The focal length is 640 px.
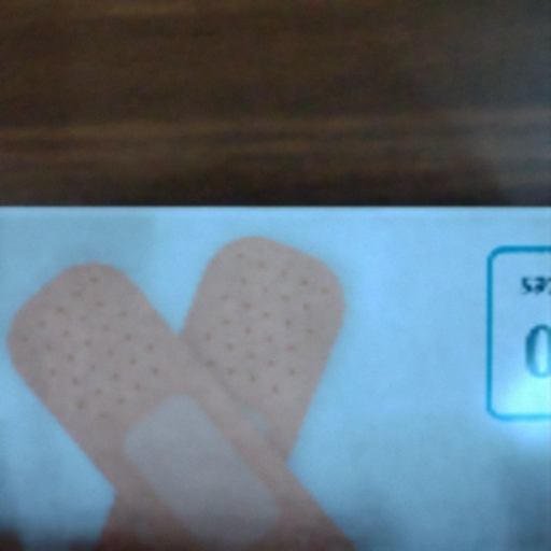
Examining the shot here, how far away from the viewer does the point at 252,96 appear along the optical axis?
101mm

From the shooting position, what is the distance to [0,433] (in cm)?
6.4

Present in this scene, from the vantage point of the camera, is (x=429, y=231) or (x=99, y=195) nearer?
(x=429, y=231)

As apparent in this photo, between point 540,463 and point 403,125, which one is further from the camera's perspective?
point 403,125

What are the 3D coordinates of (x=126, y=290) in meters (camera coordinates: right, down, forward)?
(-0.015, 0.001, 0.064)

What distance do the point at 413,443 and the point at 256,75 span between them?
63 millimetres

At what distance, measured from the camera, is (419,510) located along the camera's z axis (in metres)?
0.06

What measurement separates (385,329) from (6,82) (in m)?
0.07

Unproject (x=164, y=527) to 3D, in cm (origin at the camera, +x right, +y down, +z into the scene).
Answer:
(-1.1, 2.5, 6.4)

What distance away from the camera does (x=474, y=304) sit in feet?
0.21

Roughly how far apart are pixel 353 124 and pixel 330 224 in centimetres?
4.3

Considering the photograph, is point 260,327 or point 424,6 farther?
point 424,6

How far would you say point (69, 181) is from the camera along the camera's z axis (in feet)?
0.33

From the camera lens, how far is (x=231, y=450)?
0.210 ft

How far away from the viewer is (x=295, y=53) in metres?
0.10

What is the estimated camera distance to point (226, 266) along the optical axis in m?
0.06

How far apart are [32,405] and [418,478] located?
0.04 meters

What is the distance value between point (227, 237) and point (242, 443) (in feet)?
0.07

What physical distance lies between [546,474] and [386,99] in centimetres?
6.1

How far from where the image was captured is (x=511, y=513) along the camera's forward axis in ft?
0.21

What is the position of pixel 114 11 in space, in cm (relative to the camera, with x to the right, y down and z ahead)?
(-2.5, -4.1, 10.0)
